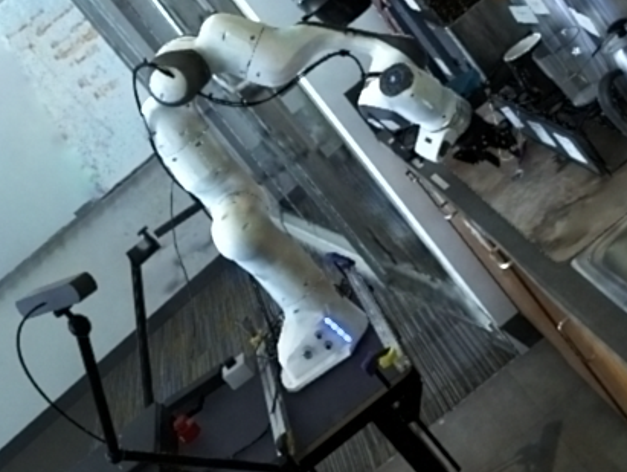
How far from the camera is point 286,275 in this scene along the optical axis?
201.6 cm

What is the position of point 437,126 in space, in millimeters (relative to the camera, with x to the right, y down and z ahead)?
(226, -201, 1819)

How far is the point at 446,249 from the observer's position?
3046 millimetres

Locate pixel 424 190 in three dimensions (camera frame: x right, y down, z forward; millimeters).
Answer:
(333, -138, 2977)

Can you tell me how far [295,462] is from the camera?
71.49 inches

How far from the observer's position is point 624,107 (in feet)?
6.230

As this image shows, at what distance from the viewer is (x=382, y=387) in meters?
1.859

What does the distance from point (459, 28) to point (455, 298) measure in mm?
1653

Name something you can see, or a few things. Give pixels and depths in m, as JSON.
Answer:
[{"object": "clear plastic container", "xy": [568, 60], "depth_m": 1.685}]

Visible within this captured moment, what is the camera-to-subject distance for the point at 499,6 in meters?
2.127

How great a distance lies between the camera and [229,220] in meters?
1.914

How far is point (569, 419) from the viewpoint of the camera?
2765 mm
